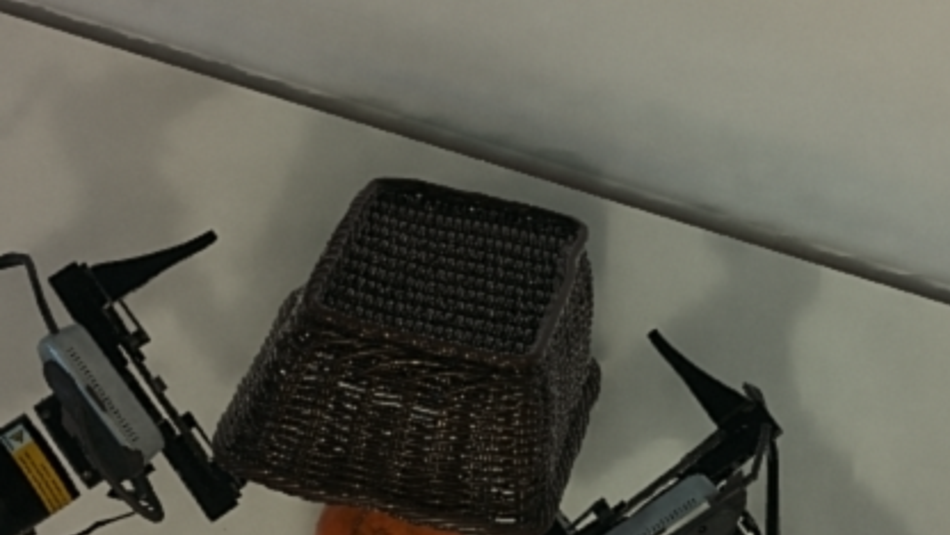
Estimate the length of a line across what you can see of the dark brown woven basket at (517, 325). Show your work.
Real size ≈ 20.1 cm
Edges: (274, 319), (600, 393)
Size in pixels = √((600 − 274)² + (393 − 319)²) = 334 px
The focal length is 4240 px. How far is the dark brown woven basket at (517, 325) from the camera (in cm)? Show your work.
Distance = focal length × real size / size in pixels = 4240 × 20.1 / 334 = 255.2 cm
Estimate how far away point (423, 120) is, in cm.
263.7
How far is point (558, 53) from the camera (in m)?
2.35
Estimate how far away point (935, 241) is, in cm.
253.2
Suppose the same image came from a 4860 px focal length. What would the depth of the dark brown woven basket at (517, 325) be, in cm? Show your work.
Distance = focal length × real size / size in pixels = 4860 × 20.1 / 334 = 292.5 cm
